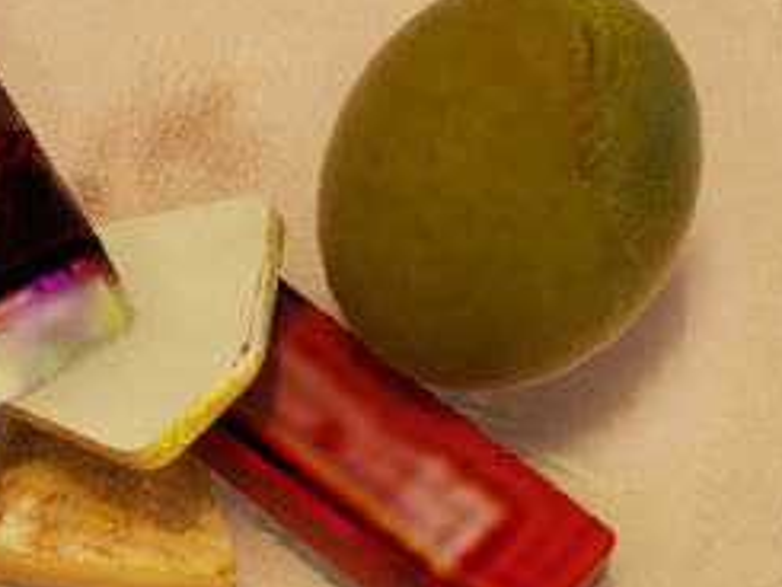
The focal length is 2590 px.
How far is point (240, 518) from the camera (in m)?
0.330
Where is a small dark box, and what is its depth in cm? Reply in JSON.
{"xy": [4, 234], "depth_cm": 30.7}
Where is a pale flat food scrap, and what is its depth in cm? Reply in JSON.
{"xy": [209, 333], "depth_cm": 30.9}
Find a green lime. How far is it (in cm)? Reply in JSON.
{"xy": [541, 173], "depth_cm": 29.6}
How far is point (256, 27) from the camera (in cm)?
35.8
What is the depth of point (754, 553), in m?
0.325
